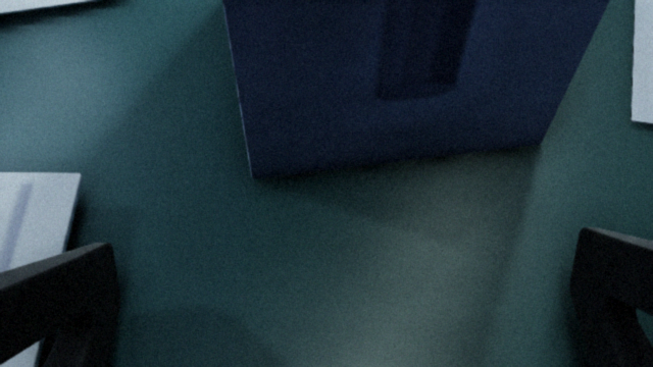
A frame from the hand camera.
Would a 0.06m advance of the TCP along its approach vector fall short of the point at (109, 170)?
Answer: no
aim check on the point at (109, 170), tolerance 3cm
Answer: no
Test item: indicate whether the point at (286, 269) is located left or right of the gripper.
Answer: left
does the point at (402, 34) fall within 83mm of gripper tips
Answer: yes
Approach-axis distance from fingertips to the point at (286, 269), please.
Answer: 0.008m
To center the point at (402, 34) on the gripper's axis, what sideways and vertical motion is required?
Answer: right: 0.010m, then up: 0.043m
